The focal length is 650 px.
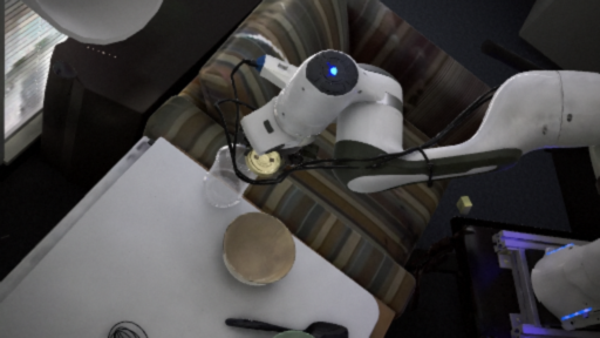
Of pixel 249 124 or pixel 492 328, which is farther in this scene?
pixel 492 328

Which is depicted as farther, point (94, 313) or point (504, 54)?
point (504, 54)

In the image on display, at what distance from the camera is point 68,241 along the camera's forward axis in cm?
121.1

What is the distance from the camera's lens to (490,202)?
2.588 meters

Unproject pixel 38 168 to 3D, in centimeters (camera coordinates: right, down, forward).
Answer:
(-79.2, -0.2, 196.4)

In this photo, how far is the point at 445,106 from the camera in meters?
1.931

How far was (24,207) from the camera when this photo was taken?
189.4 cm

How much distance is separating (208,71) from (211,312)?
0.532 metres

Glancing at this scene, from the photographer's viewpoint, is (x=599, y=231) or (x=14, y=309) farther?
(x=599, y=231)

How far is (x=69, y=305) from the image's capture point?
1.159 meters

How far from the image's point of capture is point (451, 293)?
2313mm

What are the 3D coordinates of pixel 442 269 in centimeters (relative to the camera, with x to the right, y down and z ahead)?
(48.5, 34.1, 221.0)

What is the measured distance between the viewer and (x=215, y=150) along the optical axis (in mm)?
1474

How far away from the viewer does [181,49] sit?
173.0 cm

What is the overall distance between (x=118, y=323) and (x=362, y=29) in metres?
1.134

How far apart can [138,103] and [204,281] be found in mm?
547

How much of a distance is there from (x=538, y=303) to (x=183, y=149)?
853 mm
